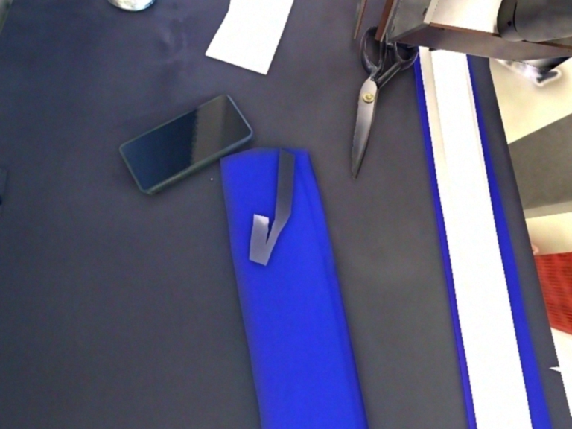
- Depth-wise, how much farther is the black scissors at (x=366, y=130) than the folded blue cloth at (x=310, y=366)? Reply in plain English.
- Looks like 62 mm.
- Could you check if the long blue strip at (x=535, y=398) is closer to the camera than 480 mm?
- yes
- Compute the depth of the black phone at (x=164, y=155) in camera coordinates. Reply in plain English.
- Around 261 mm.
